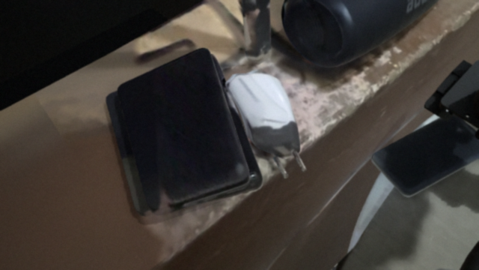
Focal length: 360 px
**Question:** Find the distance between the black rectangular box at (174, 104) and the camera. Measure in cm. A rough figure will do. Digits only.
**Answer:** 33

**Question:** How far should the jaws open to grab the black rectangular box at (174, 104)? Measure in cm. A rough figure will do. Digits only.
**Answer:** 9

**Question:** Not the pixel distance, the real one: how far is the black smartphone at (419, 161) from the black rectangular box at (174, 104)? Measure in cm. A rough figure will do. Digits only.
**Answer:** 32

